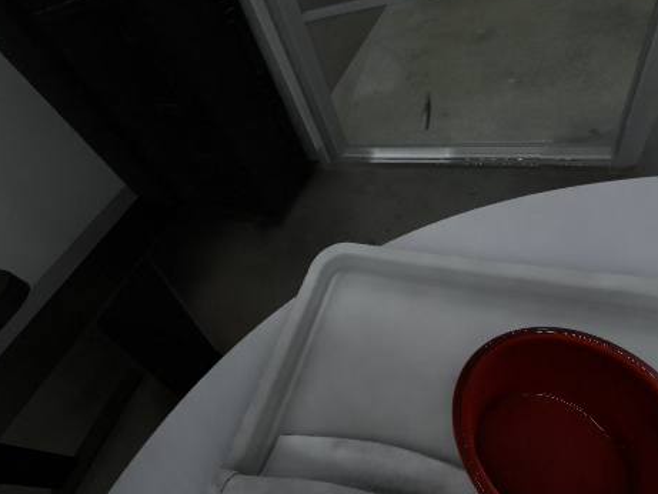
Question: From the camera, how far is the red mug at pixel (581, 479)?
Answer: Roughly 20.5 cm from the viewpoint.

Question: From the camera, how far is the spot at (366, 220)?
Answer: Roughly 138.5 cm from the viewpoint.

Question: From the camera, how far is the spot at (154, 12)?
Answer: Roughly 92.8 cm from the viewpoint.

